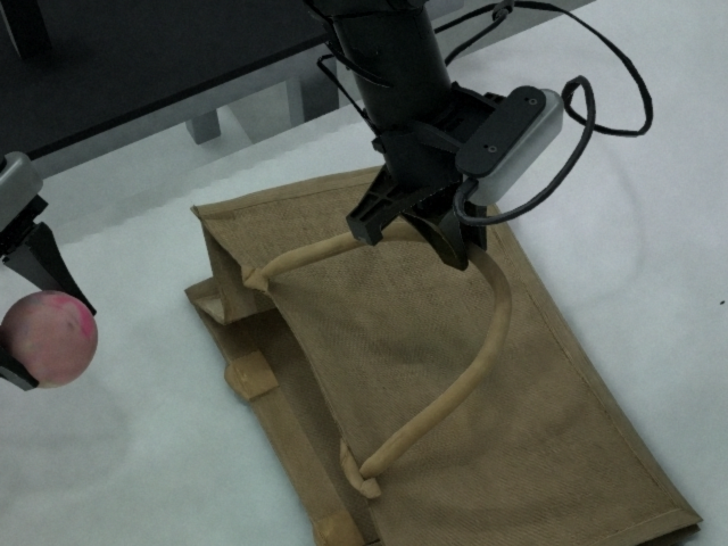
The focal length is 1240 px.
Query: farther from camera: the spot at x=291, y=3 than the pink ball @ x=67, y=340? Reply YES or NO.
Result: YES
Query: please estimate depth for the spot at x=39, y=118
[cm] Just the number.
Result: 107.4
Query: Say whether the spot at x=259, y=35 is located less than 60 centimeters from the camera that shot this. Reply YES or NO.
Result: NO
